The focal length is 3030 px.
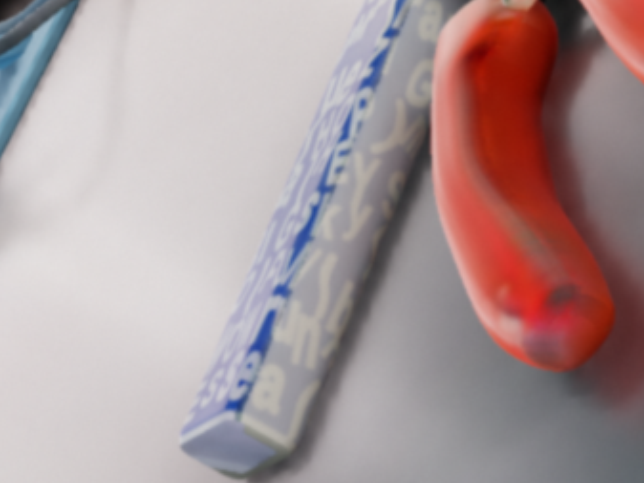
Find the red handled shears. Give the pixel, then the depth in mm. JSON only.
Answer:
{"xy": [492, 178], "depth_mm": 373}

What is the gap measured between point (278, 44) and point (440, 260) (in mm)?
157

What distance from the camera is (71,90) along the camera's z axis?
733 millimetres

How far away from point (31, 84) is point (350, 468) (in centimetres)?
37.9

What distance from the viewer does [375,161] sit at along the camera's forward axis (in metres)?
0.447

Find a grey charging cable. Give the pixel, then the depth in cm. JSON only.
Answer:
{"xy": [23, 25], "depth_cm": 68.6}

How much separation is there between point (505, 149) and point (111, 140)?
0.286 metres

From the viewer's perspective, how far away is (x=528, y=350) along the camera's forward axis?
0.340 metres

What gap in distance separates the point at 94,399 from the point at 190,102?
0.082 meters

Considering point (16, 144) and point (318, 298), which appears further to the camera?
point (16, 144)

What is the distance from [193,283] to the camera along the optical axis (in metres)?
0.534

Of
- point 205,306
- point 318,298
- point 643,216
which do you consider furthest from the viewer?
point 205,306

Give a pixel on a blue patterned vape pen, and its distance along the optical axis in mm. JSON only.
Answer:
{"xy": [300, 344], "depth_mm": 433}

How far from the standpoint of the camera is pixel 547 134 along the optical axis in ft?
1.338

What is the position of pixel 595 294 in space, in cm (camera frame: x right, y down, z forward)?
(3.0, 0.6, 33.6)

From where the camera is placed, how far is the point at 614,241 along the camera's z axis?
1.200 ft

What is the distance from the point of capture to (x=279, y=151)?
20.81 inches

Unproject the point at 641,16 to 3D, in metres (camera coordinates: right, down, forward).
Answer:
(0.037, -0.026, 0.351)

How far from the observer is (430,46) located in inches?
18.00

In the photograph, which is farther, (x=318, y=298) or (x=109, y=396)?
(x=109, y=396)
